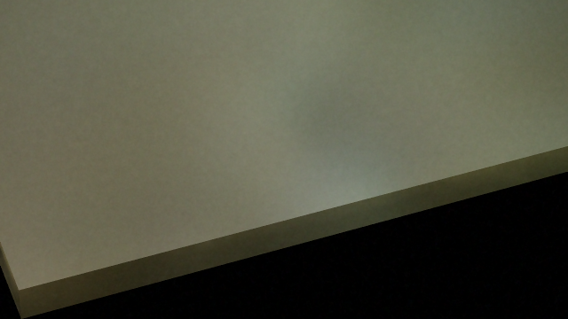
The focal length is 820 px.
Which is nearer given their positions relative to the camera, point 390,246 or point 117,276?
point 117,276

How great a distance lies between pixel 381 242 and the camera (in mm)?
1594

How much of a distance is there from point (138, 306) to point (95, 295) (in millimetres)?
82

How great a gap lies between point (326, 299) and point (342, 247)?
139 millimetres

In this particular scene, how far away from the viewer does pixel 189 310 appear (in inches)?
60.56

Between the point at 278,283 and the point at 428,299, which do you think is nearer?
the point at 278,283

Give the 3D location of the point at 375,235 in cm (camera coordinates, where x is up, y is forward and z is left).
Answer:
(-14.7, 157.7, -17.8)

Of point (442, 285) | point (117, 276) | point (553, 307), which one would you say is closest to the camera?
point (117, 276)

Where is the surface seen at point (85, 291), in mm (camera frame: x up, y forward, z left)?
(-237, 1463, 356)

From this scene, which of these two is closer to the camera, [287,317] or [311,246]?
[311,246]

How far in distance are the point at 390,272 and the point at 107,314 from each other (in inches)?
22.28

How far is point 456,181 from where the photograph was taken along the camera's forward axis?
5.383ft

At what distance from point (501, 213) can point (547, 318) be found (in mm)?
428

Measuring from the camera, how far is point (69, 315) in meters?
1.450

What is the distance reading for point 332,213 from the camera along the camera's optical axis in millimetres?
1588

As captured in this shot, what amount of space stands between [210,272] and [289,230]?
0.172 metres

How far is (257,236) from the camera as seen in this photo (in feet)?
5.082

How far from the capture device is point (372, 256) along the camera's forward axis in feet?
5.283

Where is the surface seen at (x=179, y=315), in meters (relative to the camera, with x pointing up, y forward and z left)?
(-0.294, 1.537, 0.197)

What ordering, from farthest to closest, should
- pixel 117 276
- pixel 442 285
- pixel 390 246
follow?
pixel 442 285 > pixel 390 246 > pixel 117 276

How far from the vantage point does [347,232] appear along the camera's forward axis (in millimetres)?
1548

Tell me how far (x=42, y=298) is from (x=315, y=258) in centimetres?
50.7

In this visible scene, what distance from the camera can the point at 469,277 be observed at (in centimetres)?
174.8
